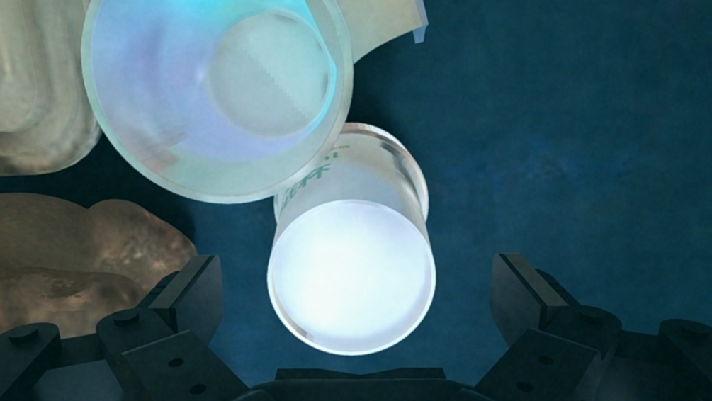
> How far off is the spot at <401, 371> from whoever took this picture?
The depth is 0.087 metres.
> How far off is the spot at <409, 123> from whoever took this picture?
The depth is 0.242 metres.
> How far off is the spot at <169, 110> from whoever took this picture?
The depth is 0.180 metres.
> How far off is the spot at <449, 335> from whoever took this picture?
The depth is 0.273 metres.
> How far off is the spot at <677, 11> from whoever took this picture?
The depth is 0.230 metres.
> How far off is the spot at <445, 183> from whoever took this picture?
The depth is 0.250 metres.
